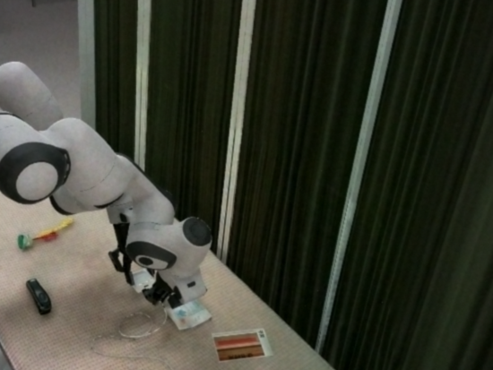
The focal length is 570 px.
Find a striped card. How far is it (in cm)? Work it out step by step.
Pixel: (240, 346)
Edge pixels: (215, 348), (268, 341)
Size in pixels = sqrt((268 - 215)^2 + (348 - 341)^2) = 53 px
Real size: about 13.9 cm
Depth = focal length * real size / size in pixels = 570 * 13.9 / 53 = 149.5 cm
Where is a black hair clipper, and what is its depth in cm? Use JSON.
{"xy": [32, 288], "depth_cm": 151.6}
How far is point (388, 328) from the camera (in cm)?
122.6
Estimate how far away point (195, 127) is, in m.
1.843
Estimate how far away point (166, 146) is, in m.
2.009
